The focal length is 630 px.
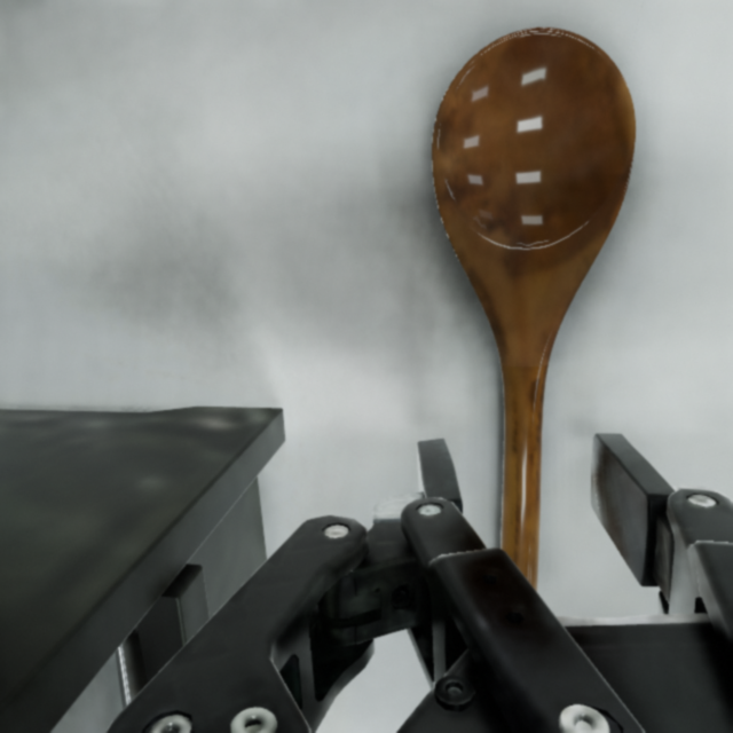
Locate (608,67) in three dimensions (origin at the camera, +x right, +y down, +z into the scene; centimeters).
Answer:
(5.7, -7.0, 14.7)

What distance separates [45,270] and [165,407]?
59 millimetres

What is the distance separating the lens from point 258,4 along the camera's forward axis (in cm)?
17.1

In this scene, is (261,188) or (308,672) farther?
(261,188)

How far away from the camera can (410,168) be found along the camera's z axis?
0.175 metres

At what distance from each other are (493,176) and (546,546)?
0.115 m

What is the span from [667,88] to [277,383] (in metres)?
0.136

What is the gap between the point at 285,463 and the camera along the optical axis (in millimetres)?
210

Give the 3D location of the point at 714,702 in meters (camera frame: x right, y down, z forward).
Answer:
(0.043, 0.042, 0.078)

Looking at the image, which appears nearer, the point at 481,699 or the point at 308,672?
the point at 481,699

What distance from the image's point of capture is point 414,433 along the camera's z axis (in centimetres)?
19.7

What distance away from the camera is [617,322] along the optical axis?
176 millimetres

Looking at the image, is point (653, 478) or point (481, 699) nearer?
point (481, 699)

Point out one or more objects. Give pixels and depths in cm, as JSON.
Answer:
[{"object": "brown wooden spoon", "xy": [538, 133], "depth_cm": 16.1}]

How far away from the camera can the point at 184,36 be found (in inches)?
6.98

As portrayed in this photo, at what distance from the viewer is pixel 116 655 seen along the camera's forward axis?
130mm

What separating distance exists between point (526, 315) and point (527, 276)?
1.1cm

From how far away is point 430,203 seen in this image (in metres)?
0.177
